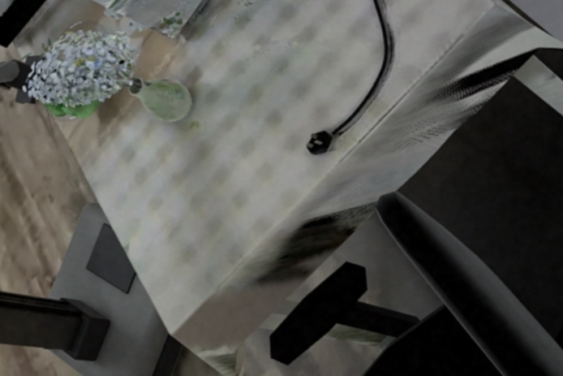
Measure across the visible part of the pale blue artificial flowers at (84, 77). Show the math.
Physical size ≈ 13.4 cm
Edges: (83, 32), (85, 104)
Size in the image = sqrt((85 - 83)^2 + (104 - 32)^2) = 72 px
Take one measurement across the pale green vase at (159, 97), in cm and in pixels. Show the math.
Physical size ≈ 8.2 cm
Edges: (148, 110), (175, 80)
Size in the image = sqrt((175 - 148)^2 + (110 - 80)^2) = 40 px
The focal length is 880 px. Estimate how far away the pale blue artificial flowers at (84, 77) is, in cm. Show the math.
Distance = focal length * physical size / size in the image = 880 * 13.4 / 72 = 163.8 cm
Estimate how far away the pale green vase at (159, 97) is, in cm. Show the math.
Distance = focal length * physical size / size in the image = 880 * 8.2 / 40 = 180.4 cm
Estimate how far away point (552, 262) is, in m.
1.969
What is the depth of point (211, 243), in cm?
163.9
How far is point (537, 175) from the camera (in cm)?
204.3
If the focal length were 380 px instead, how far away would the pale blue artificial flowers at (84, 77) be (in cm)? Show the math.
Distance = focal length * physical size / size in the image = 380 * 13.4 / 72 = 70.7 cm
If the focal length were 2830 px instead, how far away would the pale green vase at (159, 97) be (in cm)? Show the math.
Distance = focal length * physical size / size in the image = 2830 * 8.2 / 40 = 580.1 cm
